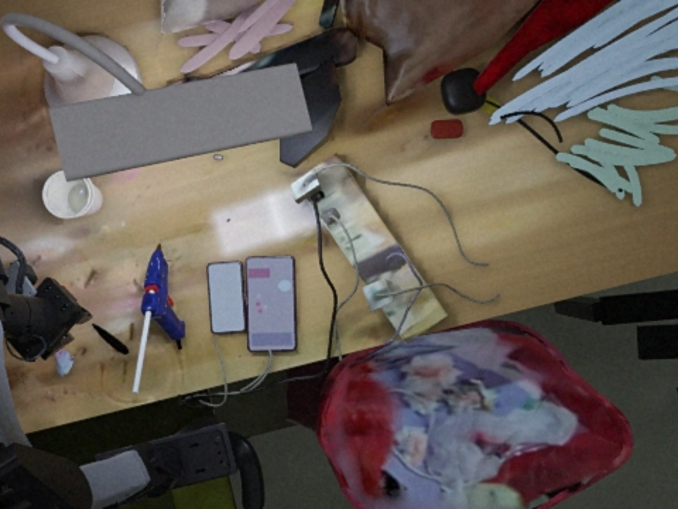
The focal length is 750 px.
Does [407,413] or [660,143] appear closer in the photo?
[660,143]

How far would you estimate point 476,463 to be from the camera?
1.453 meters

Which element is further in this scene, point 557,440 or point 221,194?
point 557,440

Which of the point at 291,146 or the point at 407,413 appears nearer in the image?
the point at 291,146

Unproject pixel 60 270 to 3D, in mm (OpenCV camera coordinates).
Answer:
(-445, 26, 1205)

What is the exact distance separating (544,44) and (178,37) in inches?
22.89

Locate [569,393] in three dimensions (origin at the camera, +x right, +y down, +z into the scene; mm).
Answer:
(451, 272, 1459)

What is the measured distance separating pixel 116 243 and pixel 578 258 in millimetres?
730

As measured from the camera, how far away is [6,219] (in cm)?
121.2

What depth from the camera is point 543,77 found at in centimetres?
117.6

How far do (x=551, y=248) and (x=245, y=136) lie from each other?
56.8 cm

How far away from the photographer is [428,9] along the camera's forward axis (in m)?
1.125

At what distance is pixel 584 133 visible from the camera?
1.171m

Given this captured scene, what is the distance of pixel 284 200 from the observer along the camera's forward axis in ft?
3.908

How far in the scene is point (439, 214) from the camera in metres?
1.179

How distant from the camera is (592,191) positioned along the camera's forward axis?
1169 millimetres

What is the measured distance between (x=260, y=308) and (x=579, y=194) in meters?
0.531
